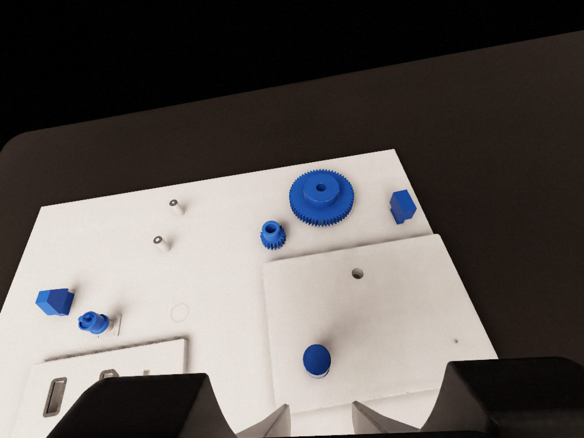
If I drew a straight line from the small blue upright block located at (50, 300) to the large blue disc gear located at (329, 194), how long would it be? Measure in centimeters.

I'd say 24.3 centimetres.

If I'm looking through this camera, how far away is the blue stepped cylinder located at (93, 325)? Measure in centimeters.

Estimated at 20.8 centimetres.

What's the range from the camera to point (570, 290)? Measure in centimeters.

22.6 centimetres from the camera.

